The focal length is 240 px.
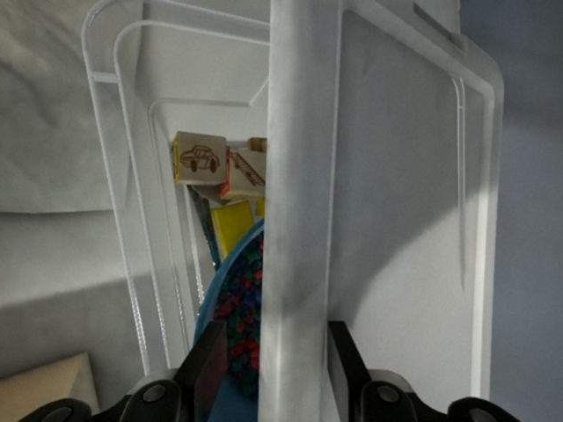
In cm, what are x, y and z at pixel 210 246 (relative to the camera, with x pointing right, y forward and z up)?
(-5.5, 18.7, -2.8)

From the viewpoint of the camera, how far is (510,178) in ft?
1.07

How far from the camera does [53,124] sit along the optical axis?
0.15m

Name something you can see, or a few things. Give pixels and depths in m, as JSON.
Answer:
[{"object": "metallic utensil", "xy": [209, 237], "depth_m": 0.186}, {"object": "wooden block", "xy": [191, 159], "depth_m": 0.150}]

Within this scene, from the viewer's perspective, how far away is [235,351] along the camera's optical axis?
0.16 m

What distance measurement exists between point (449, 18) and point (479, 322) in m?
0.39

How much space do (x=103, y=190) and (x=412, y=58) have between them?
0.662 feet

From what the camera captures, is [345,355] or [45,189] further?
[45,189]

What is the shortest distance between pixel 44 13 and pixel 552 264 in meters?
0.55

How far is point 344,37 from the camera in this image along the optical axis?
0.10 m

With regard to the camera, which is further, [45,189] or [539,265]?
[539,265]

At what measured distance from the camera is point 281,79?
86 millimetres

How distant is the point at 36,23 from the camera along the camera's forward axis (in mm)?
141

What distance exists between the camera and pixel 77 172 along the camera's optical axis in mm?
153

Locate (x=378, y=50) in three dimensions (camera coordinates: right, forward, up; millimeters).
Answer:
(45, 111, 74)

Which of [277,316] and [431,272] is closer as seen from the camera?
[277,316]

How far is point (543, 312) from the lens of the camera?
1.074 ft

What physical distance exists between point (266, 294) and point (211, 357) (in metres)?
0.03
